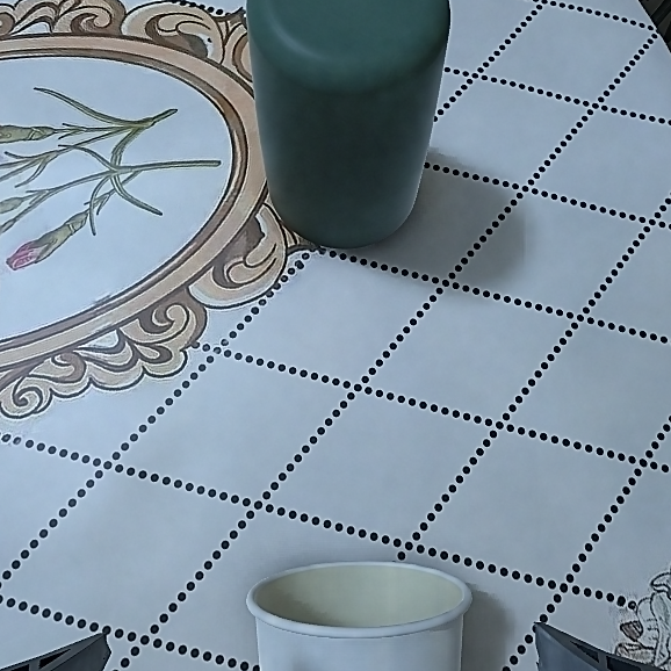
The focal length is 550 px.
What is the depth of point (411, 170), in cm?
21.4
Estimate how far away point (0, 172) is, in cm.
25.7
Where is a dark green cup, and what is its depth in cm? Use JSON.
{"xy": [318, 77], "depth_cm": 15.9}
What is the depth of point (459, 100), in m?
0.280
